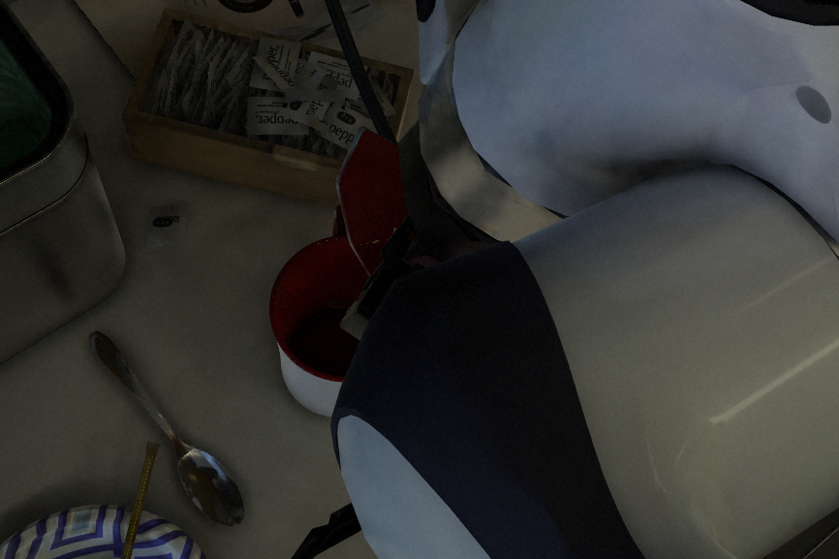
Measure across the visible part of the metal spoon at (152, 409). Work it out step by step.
True size: about 15.6 cm
Edge pixels: (93, 331), (238, 523)
Apparent size = sqrt((238 - 93)^2 + (523 - 331)^2) = 241 px
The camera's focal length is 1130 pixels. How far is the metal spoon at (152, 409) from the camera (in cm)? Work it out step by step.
Depth = focal length * true size / apparent size = 1130 * 15.6 / 241 = 73.1 cm
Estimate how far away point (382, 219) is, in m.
0.555
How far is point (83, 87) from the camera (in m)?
0.811
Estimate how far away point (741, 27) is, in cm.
23.9
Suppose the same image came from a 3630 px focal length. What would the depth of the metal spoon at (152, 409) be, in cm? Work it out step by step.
Depth = focal length * true size / apparent size = 3630 * 15.6 / 241 = 235.0 cm
